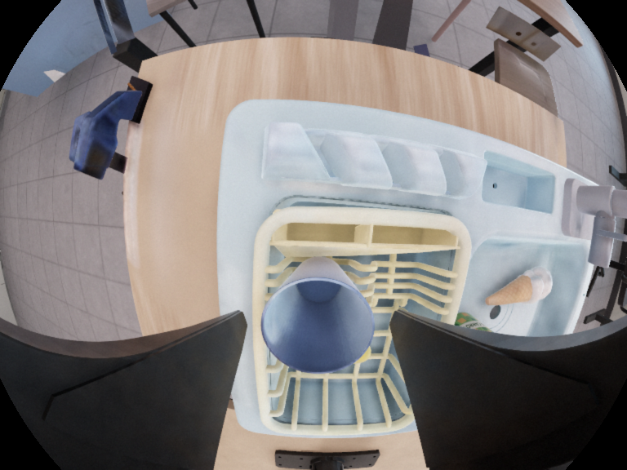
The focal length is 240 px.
Input: How far to go forward till I'm level with the yellow dish rack at (300, 244), in millimeters? Leave out the unit.
Output: 38
Input: Please say if the blue clamp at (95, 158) is on the left or right of the tool.
Output: left
Input: the spot at (339, 321) less than 60 mm from the end effector fingertips
Output: yes
Input: Could you tell me how far to the left or right the blue cup at (312, 297) is from the fingers, in millimeters? Leave out the unit. Positive means right.
Output: -3
